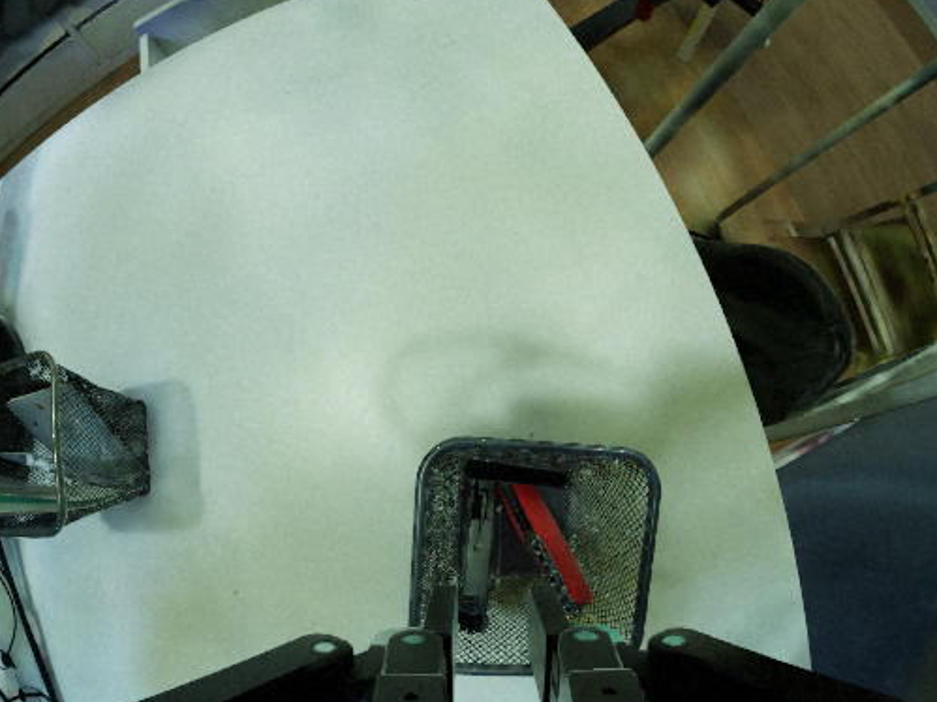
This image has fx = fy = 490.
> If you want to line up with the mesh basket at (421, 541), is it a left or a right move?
Left
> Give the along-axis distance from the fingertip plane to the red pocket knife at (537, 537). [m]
0.105 metres
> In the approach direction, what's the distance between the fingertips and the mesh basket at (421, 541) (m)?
0.041 metres
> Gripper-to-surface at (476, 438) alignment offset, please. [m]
0.005 metres left and 0.053 metres up
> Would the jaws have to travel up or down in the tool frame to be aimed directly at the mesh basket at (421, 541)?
Up
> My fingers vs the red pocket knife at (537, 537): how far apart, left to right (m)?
0.028 metres right
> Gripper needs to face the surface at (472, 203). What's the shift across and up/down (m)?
0.006 metres left and 0.203 metres up
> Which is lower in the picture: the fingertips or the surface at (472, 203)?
The fingertips
